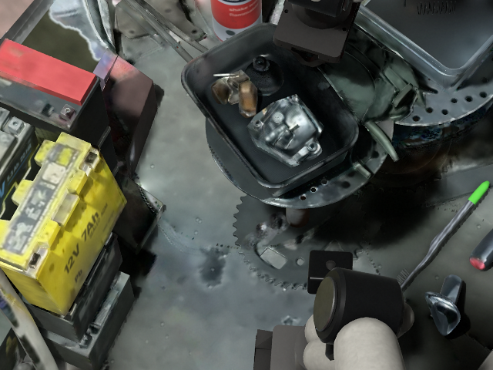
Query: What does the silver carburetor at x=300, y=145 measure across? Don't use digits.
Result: Seven centimetres
